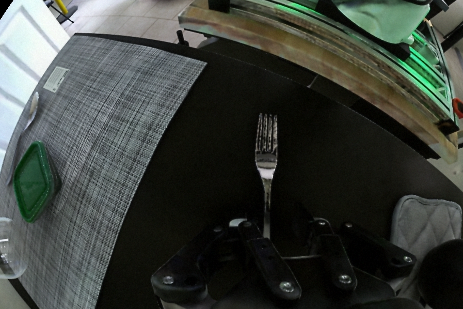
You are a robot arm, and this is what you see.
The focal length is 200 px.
Along the gripper's own up/down axis, how far is the silver fork from the gripper's pointing line? Answer in centimeters. Tell me briefly.
Answer:
Roughly 2.6 centimeters up.
Along the gripper's own up/down axis, how far is the silver spoon from the gripper's pointing line? Answer in centimeters. Tell me briefly.
Answer:
Roughly 13.5 centimeters up.
Along the gripper's own up/down axis, how far is the spot at pixel column 70, row 150 from the gripper's pointing line? Answer in centimeters. Tell me briefly.
Answer:
Roughly 5.6 centimeters up.
Along the gripper's own up/down axis, how far is the spot at pixel column 182, row 109 from the gripper's pointing line? Answer in centimeters. Tell me briefly.
Answer:
Roughly 9.1 centimeters up.
Along the gripper's own up/down axis, how far is the spot at pixel column 422, row 217 from the gripper's pointing line? Answer in centimeters. Tell me briefly.
Answer:
Roughly 3.5 centimeters down.
Horizontally speaking, is the silver spoon right of the tool tip? (yes/no)
Answer:
No.
gripper to the spot at pixel column 422, row 217: go left or go right? Tell me briefly.
Answer:
right
Give the along-axis distance from the fingertip plane to the silver fork. Answer in centimeters. Tell me briefly.
Answer:
About 3.9 centimeters along the axis.
